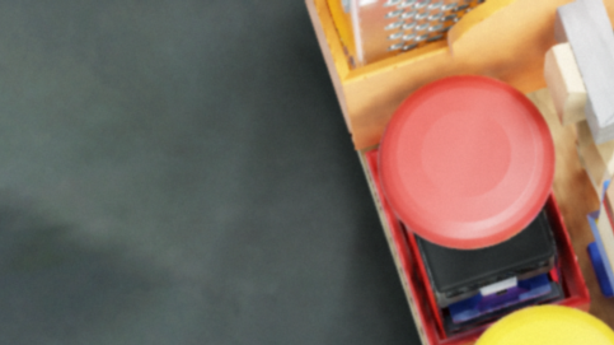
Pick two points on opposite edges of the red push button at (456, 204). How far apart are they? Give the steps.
Real span: about 3.6 cm
Edge pixels: (403, 222), (555, 171)
Span in the image = sqrt((555 - 403)^2 + (222 - 171)^2) = 160 px
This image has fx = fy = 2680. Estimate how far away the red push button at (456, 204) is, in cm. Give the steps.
Distance = focal length * real span / span in the image = 2680 * 3.6 / 160 = 60.3 cm
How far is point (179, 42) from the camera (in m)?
0.697
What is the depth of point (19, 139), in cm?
69.5
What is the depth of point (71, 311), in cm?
68.7
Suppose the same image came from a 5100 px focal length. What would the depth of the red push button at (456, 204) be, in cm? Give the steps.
Distance = focal length * real span / span in the image = 5100 * 3.6 / 160 = 114.8 cm
